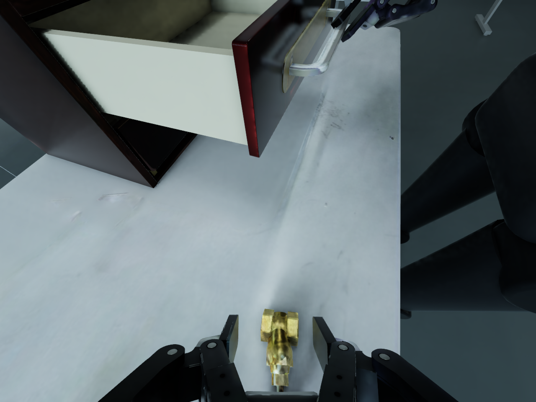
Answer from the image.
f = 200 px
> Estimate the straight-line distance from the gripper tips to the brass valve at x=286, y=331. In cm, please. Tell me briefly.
My estimate: 4 centimeters.
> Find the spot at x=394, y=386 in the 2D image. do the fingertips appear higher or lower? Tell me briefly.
The fingertips are higher in the 2D image.
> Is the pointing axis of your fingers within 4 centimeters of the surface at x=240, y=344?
Nope
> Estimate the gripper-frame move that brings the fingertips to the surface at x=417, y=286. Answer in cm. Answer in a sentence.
The TCP reaches the surface at x=417, y=286 after a tool-frame translation of 30 centimeters to the right, 5 centimeters down and 26 centimeters forward.
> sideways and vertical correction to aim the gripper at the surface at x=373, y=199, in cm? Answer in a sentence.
Translate 14 centimeters to the right and 11 centimeters up.
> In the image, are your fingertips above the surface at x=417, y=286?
Nope.
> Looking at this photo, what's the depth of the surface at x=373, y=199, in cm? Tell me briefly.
Around 29 centimeters.
